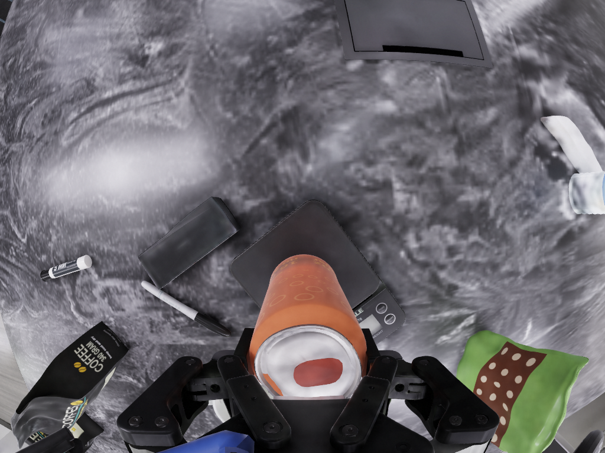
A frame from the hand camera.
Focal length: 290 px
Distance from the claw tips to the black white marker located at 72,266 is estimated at 0.364 metres.
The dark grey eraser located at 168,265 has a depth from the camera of 0.315 metres.
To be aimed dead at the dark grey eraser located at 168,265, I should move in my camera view up.
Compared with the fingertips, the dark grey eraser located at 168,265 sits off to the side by 0.159 metres to the left.
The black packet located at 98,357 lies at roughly 0.300 metres from the camera.
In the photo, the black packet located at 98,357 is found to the left of the gripper.
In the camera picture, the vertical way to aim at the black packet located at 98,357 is down.
